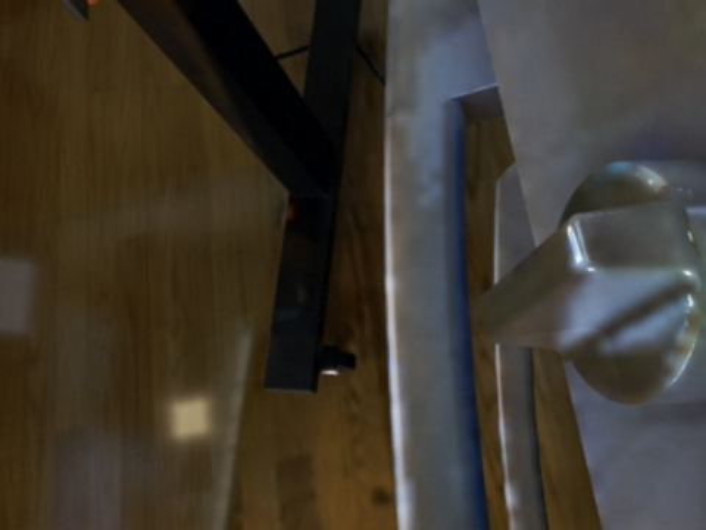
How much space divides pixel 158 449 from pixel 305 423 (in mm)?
239

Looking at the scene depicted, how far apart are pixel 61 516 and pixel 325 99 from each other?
76.1 centimetres

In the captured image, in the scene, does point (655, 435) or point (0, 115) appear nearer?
point (655, 435)

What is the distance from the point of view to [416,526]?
20.2 centimetres

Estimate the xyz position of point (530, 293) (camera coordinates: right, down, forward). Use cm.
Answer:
(3.0, 0.5, 12.5)

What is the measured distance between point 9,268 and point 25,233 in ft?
0.225

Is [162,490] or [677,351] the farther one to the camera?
[162,490]

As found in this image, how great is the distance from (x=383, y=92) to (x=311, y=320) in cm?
41.9

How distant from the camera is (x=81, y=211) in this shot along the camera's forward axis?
1.342 metres

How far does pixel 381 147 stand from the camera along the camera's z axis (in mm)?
1207

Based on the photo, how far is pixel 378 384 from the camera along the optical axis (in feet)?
3.551

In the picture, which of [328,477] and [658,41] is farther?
[328,477]

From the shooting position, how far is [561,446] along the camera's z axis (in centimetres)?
98.2

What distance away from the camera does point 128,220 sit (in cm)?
130.6

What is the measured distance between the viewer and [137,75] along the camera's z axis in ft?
4.617

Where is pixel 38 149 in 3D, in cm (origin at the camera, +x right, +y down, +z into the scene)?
(-58.6, -21.6, 141.9)

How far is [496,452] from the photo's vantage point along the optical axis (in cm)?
100.4
